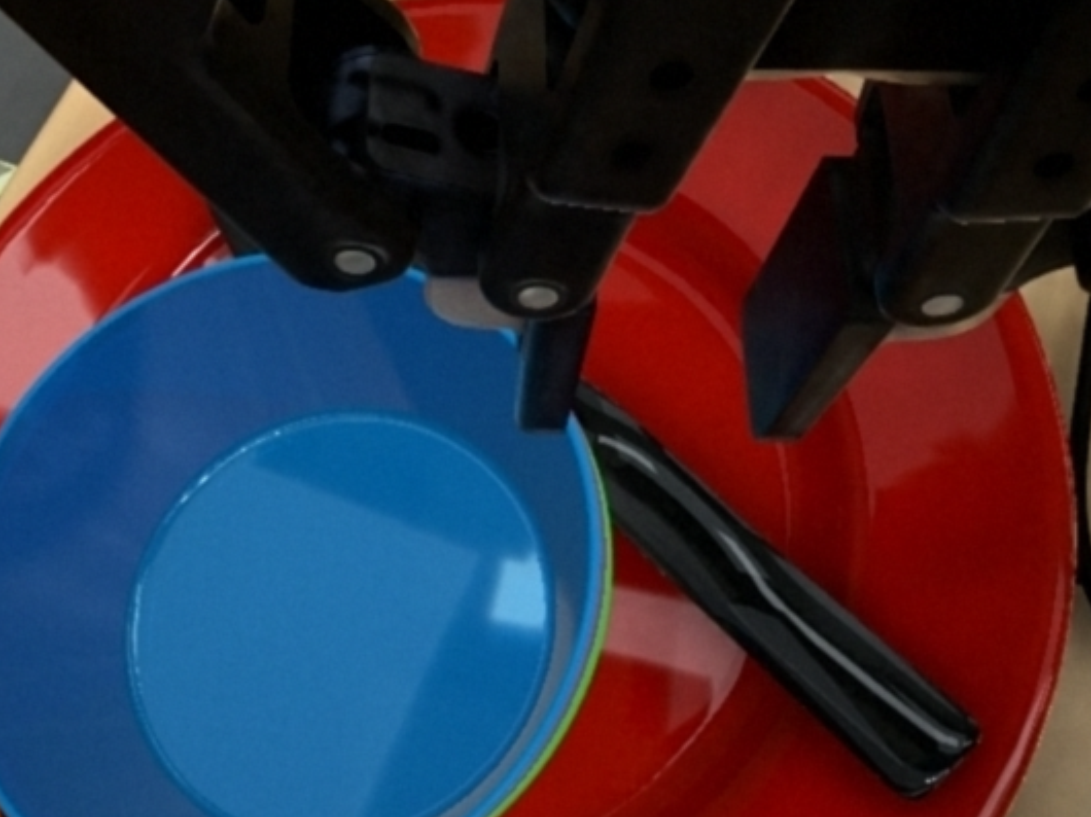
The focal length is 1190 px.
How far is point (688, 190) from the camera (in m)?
0.273
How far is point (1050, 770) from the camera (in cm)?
23.0
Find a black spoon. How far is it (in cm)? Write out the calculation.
Position in the image: (639, 478)
Edge pixels: (720, 627), (783, 555)
Size in pixels = √((783 − 720)² + (627 − 555)²) = 96 px
Real size ≈ 1.8 cm
Depth = focal length × real size ÷ size in pixels = 1190 × 1.8 ÷ 96 = 22.3 cm
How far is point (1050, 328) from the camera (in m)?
0.261
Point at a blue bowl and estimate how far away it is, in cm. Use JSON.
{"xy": [206, 647], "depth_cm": 25.2}
